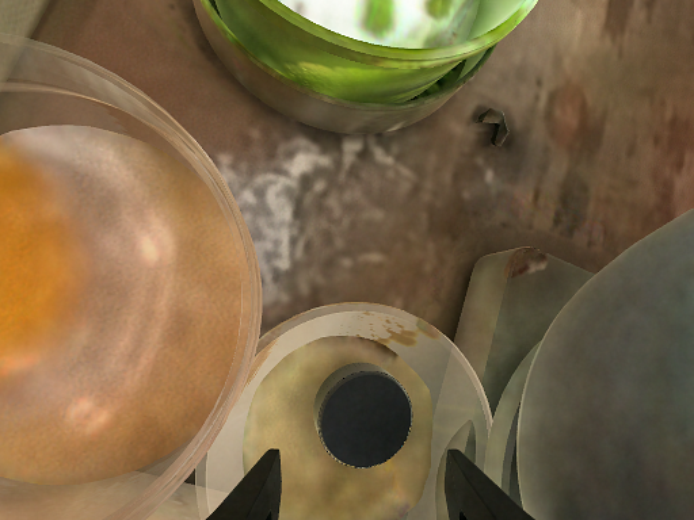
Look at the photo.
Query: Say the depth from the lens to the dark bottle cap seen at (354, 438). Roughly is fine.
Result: about 0.16m
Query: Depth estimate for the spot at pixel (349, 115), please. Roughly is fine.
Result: about 0.19m
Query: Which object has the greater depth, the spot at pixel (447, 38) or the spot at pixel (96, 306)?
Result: the spot at pixel (447, 38)
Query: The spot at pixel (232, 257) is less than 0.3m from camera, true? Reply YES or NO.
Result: YES
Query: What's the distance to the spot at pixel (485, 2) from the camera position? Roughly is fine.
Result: about 0.21m
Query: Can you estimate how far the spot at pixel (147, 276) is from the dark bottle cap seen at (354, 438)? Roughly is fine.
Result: about 0.10m
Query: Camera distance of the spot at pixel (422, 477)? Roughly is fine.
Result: about 0.18m
